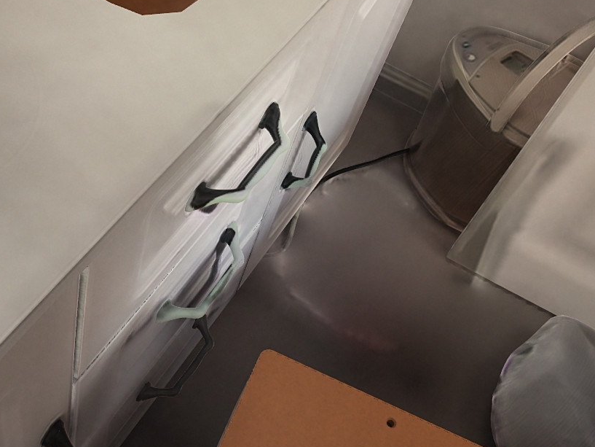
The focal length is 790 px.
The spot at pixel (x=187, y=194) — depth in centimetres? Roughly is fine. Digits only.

62

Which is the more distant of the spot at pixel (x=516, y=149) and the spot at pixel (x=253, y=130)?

spot at pixel (x=516, y=149)

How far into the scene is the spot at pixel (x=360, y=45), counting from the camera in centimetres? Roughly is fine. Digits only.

99

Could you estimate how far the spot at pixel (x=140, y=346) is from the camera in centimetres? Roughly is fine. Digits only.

80

